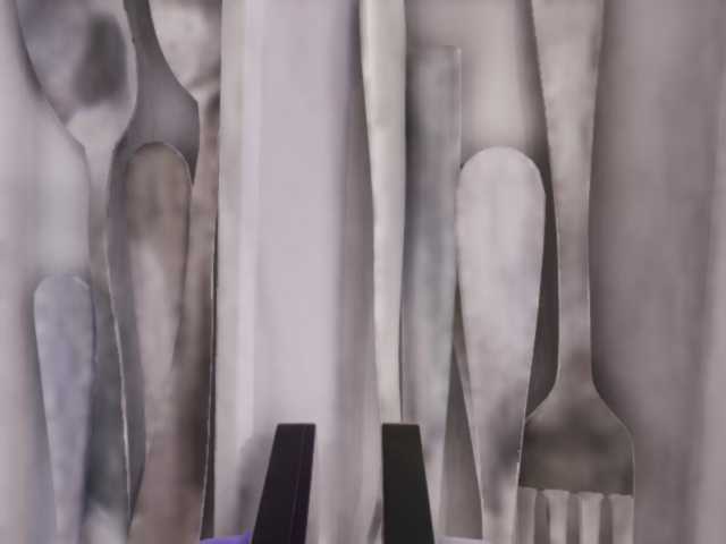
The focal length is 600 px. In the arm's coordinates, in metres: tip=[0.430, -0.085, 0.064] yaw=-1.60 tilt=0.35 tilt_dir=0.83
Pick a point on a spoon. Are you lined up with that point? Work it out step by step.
Spoon: at (89, 42)
Where the gripper would land: (389, 416)
Offset right in the picture ≈ -0.076 m
Offset up in the picture ≈ 0.092 m
Picture right, in the arm's axes = (cos(yaw), sin(yaw)) = (cos(-1.60), sin(-1.60)) = (-0.029, -1.000)
Picture up, in the arm's axes = (-sin(yaw), cos(yaw)) = (1.000, -0.029)
Move = offset right × picture right + offset up × picture up = -0.076 × (-0.029, -1.000) + 0.092 × (1.000, -0.029) = (0.094, 0.073) m
New position = tip + move = (0.430, -0.085) + (0.094, 0.073) = (0.524, -0.012) m
Distance to move = √(0.094² + 0.073²) = 0.119 m
Lined up (within 0.02 m)? 0.119 ≥ 0.02, so no
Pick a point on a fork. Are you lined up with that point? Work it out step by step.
Fork: at (583, 439)
Where the gripper would land: (389, 416)
Offset right in the picture ≈ 0.043 m
Offset up in the picture ≈ -0.001 m
Picture right, in the arm's axes = (cos(yaw), sin(yaw)) = (cos(-1.60), sin(-1.60)) = (-0.029, -1.000)
Picture up, in the arm's axes = (-sin(yaw), cos(yaw)) = (1.000, -0.029)
Move = offset right × picture right + offset up × picture up = 0.043 × (-0.029, -1.000) + (-0.001) × (1.000, -0.029) = (-0.002, -0.043) m
New position = tip + move = (0.430, -0.085) + (-0.002, -0.043) = (0.428, -0.128) m
Distance to move = √((-0.002)² + (-0.043)²) = 0.043 m
Lined up (within 0.02 m)? 0.043 ≥ 0.02, so no
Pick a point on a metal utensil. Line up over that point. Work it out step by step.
Metal utensil: at (61, 391)
Where the gripper would land: (389, 416)
Offset right in the picture ≈ -0.088 m
Offset up in the picture ≈ 0.001 m
Picture right, in the arm's axes = (cos(yaw), sin(yaw)) = (cos(-1.60), sin(-1.60)) = (-0.029, -1.000)
Picture up, in the arm's axes = (-sin(yaw), cos(yaw)) = (1.000, -0.029)
Move = offset right × picture right + offset up × picture up = -0.088 × (-0.029, -1.000) + 0.001 × (1.000, -0.029) = (0.004, 0.088) m
New position = tip + move = (0.430, -0.085) + (0.004, 0.088) = (0.434, 0.003) m
Distance to move = √(0.004² + 0.088²) = 0.088 m
Already lined up (within 0.02 m)? 0.088 ≥ 0.02, so no
